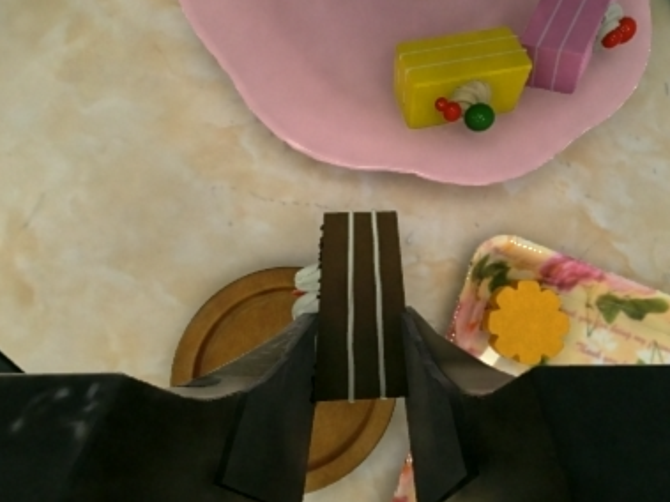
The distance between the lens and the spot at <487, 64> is 16.8 cm.
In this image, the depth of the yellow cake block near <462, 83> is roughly 17.0 cm.
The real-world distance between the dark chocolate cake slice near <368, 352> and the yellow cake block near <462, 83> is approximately 13.5 cm.
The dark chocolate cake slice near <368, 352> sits 12.1 cm from the camera.
